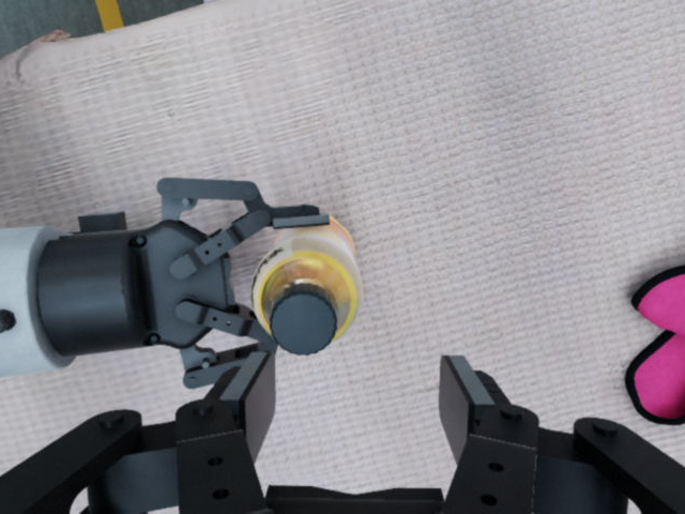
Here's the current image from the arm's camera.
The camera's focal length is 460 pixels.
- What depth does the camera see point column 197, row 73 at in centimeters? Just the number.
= 39.6
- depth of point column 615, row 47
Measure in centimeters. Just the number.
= 38.0
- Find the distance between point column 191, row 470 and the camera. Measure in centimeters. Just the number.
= 7.6
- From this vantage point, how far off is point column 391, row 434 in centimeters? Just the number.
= 43.9
